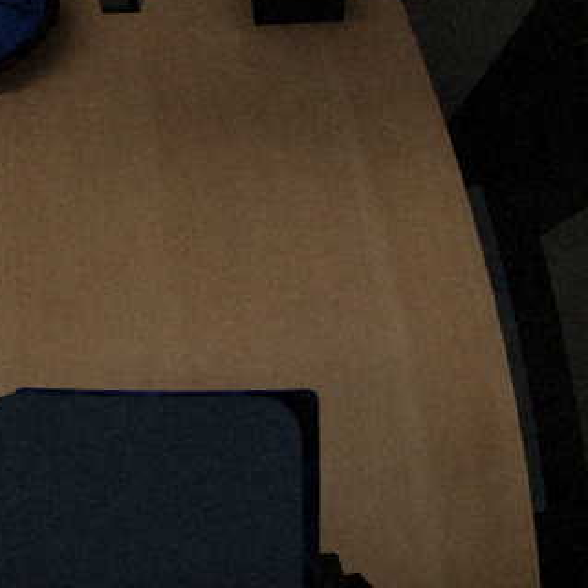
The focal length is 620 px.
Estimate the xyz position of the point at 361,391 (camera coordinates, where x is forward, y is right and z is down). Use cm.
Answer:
(28.5, 3.2, 4.5)

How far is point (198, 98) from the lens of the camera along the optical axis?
304 millimetres

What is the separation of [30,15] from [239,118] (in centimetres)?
12.2

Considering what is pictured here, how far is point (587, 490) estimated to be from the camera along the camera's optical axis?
0.99m

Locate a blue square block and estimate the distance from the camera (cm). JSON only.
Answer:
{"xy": [169, 488], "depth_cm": 10.5}

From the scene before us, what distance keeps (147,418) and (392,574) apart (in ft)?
0.69

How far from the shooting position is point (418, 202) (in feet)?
1.02

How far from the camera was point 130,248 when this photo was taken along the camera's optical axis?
28.2 cm

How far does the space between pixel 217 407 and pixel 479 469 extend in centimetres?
21.6

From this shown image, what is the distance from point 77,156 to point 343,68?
150 millimetres

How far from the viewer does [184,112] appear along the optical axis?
301 millimetres

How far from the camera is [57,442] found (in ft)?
0.34

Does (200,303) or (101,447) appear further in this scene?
(200,303)

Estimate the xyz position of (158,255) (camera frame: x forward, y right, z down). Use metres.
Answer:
(0.283, -0.063, -0.018)

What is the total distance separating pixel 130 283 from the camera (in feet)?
0.91

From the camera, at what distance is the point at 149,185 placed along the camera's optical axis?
0.951 ft
